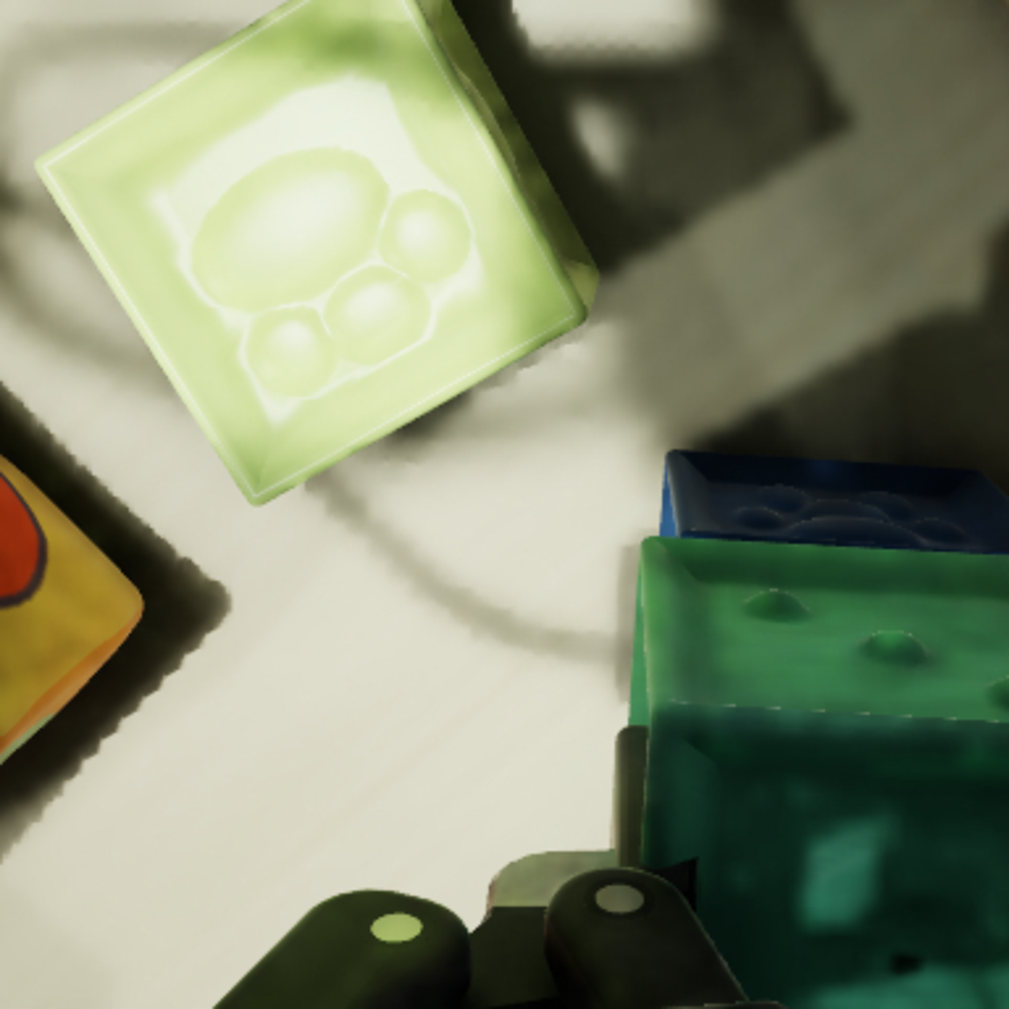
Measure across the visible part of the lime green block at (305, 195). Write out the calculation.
True span ≈ 5.3 cm
Opposite edges: (218, 42), (428, 410)
Apparent span = √((428 - 218)² + (410 - 42)²) = 424 px
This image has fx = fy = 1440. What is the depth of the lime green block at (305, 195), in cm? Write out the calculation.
Depth = focal length × true span / apparent span = 1440 × 5.3 / 424 = 18.0 cm
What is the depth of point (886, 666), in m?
0.148
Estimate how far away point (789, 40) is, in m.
0.226
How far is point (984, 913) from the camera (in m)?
0.133
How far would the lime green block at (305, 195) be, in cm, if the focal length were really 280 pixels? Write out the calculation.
Depth = focal length × true span / apparent span = 280 × 5.3 / 424 = 3.5 cm
